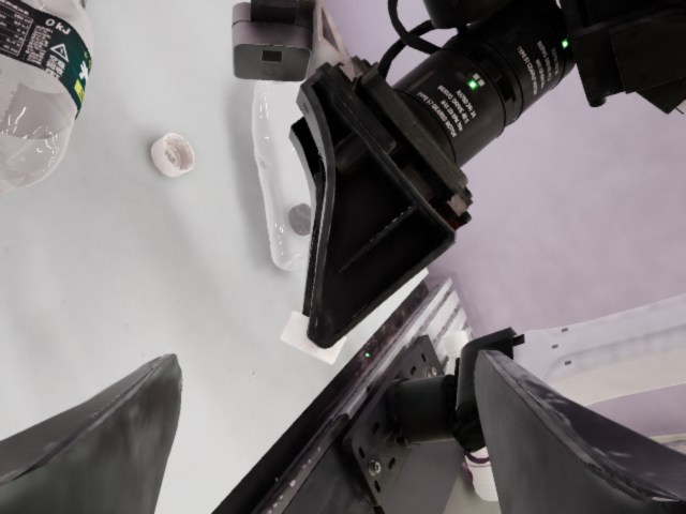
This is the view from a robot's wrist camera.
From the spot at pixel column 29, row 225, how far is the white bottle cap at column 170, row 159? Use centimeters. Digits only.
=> 12.9
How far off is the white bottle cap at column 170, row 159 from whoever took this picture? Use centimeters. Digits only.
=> 42.8
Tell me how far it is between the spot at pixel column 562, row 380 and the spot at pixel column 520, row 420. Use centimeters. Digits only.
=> 37.2
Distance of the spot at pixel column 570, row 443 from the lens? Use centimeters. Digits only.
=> 8.8
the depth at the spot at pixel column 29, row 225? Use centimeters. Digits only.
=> 32.2
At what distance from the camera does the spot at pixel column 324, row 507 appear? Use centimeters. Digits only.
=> 46.0
